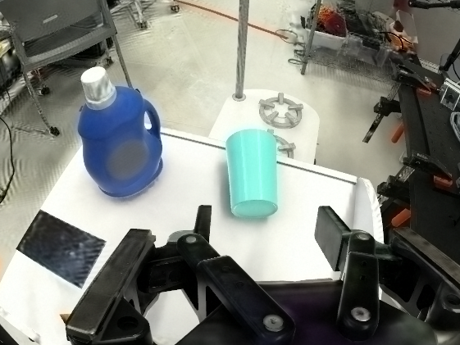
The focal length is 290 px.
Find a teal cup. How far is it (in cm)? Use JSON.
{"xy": [245, 196], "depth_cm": 23.0}
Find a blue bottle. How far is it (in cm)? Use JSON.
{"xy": [120, 136], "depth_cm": 20.9}
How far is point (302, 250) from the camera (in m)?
0.244
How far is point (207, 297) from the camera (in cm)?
9.6
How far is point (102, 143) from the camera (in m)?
0.205
